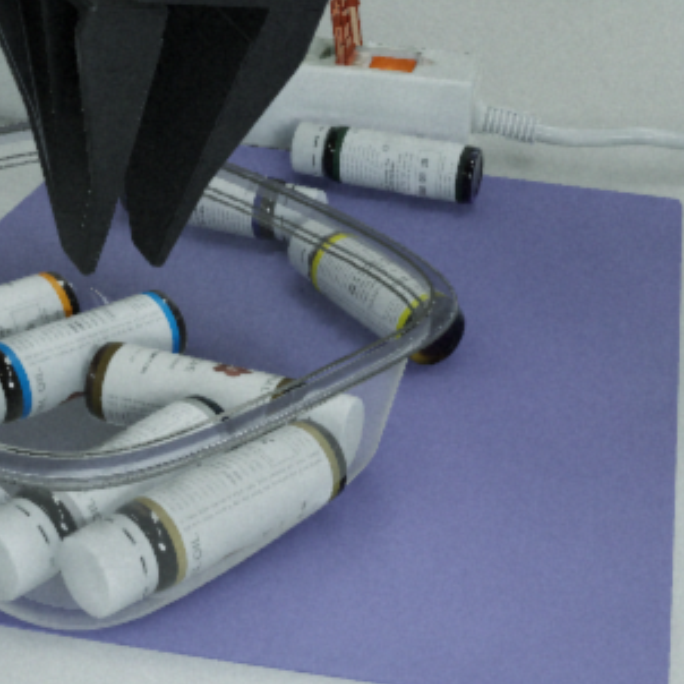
### At what distance from the camera does the white bottle seen at (395,155) appear in centimetres?
58.5 centimetres

### At what distance from the camera does pixel (673,517) appear in centimetres?
39.5 centimetres

### At what distance from the camera does pixel (422,635) appear in centimetres?
34.7 centimetres

### At what distance from the camera does pixel (657,200) appear in centimetres?
60.1 centimetres

### At what distance from the camera does pixel (143,243) appear in centimetres?
38.6 centimetres

